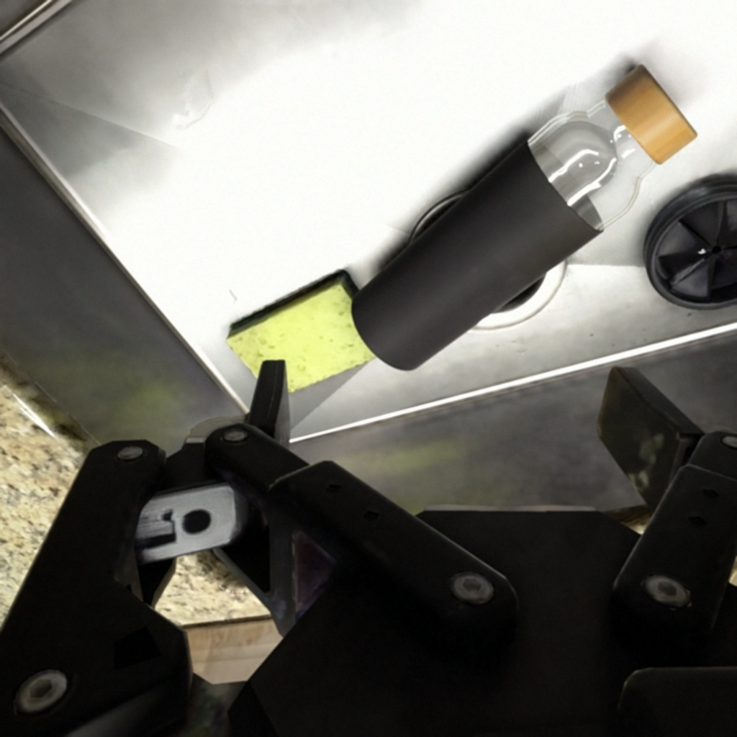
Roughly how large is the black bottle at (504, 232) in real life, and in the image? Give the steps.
Physical size ≈ 20.0 cm
Endpoints: (364, 343), (630, 133)
Size in pixels = √((630 - 364)² + (343 - 133)²) = 339 px
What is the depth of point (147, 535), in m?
0.109
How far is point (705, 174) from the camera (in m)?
0.370
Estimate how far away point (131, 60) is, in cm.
37.6
